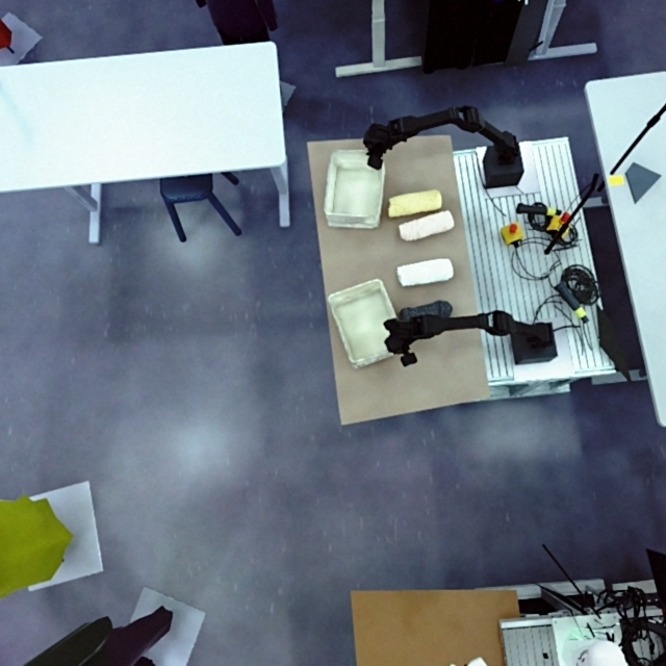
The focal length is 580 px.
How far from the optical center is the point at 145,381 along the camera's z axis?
3.339 m

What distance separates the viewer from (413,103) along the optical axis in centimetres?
359.8

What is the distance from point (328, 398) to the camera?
3.229 metres

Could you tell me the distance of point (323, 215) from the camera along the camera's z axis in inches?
98.68

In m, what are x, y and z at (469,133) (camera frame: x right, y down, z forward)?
(0.826, -1.203, 3.520)

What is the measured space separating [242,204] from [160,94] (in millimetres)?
926

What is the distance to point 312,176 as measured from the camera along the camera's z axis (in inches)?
100.52

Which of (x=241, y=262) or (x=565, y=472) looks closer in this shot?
(x=565, y=472)

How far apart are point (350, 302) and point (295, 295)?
1037mm

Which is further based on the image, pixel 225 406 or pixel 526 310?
pixel 225 406

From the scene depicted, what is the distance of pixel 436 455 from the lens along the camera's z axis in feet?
10.207

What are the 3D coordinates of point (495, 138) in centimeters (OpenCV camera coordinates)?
(64.3, -76.6, 230.2)

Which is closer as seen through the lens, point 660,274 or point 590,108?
point 660,274

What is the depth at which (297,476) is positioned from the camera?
10.327 feet

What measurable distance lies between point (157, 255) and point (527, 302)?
2.169 metres

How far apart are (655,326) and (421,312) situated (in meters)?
1.005

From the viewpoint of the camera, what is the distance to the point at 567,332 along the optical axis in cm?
245.0
